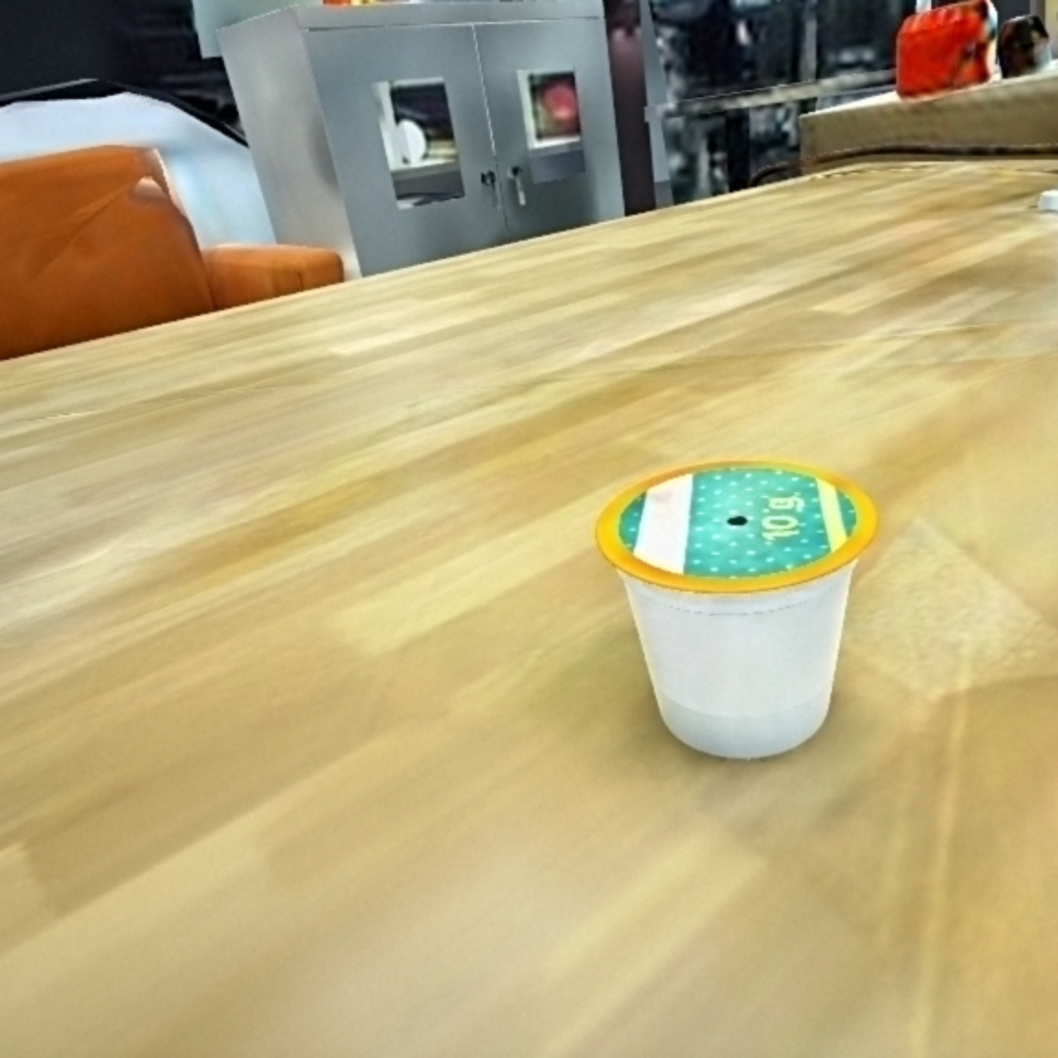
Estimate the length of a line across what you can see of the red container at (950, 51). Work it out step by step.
Physical size ≈ 11.6 cm
Opposite edges: (896, 51), (995, 51)
Size in the image = 995 - 896 = 99 px
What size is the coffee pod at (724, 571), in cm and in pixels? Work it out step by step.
Physical size ≈ 5.7 cm
Opposite edges: (679, 738), (754, 461)
Size in the image = √((754 - 679)² + (738 - 461)²) = 287 px
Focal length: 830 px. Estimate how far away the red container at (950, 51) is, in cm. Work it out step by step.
Depth = focal length · physical size / size in the image = 830 · 11.6 / 99 = 97.3 cm
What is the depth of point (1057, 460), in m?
0.258
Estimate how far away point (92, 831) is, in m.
0.159
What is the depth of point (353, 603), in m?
0.225
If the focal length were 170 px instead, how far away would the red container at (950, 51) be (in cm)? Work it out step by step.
Depth = focal length · physical size / size in the image = 170 · 11.6 / 99 = 19.9 cm
